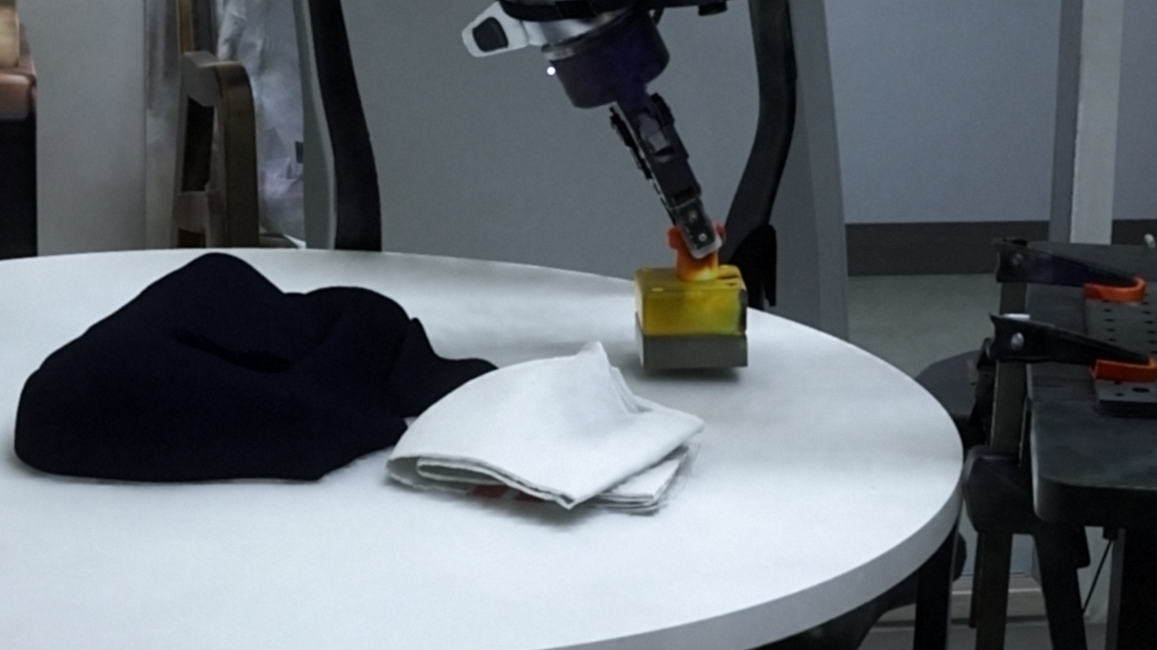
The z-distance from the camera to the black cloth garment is 6.0 feet.
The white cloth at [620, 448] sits 6.1 feet from the camera.
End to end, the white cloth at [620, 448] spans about 0.5 feet.
